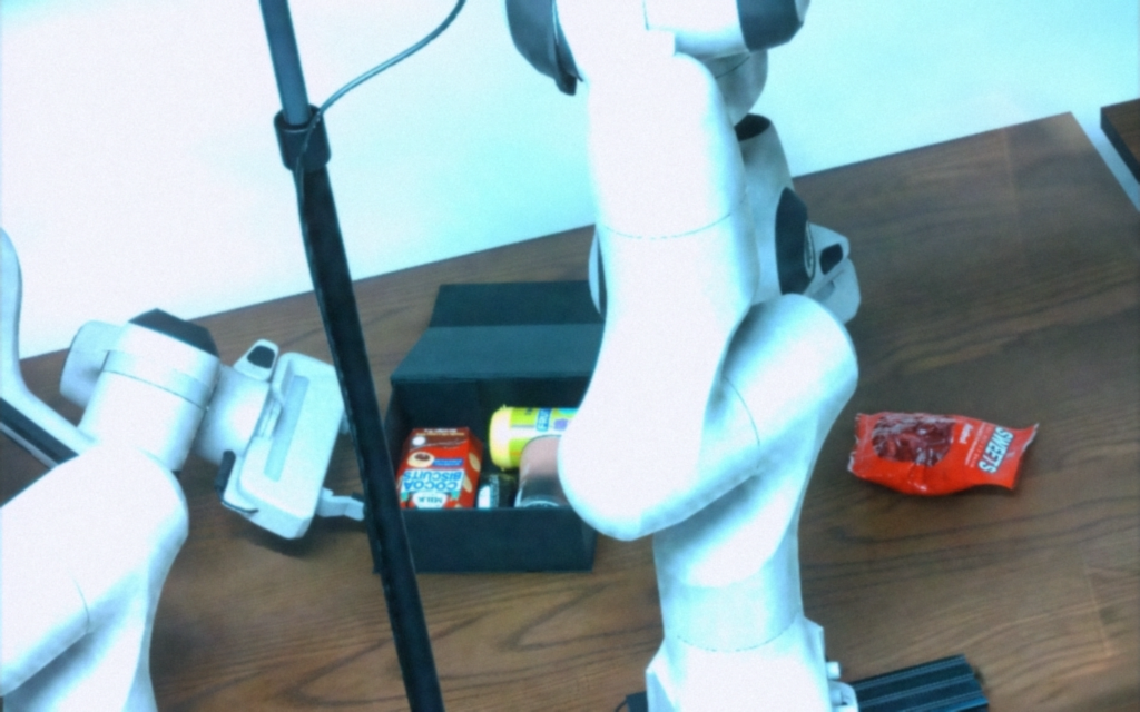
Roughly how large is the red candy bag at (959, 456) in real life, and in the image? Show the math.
True size ≈ 15.6 cm
Endpoints: (853, 448), (1023, 462)
Apparent size = √((1023 − 853)² + (462 − 448)²) = 171 px
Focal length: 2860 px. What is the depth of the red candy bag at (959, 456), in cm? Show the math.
Distance = focal length × true size / apparent size = 2860 × 15.6 / 171 = 260.9 cm
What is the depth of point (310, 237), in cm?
192.5
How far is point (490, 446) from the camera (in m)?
2.636
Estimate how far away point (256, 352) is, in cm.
262.3
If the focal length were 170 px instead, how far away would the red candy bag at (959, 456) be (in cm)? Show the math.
Distance = focal length × true size / apparent size = 170 × 15.6 / 171 = 15.5 cm
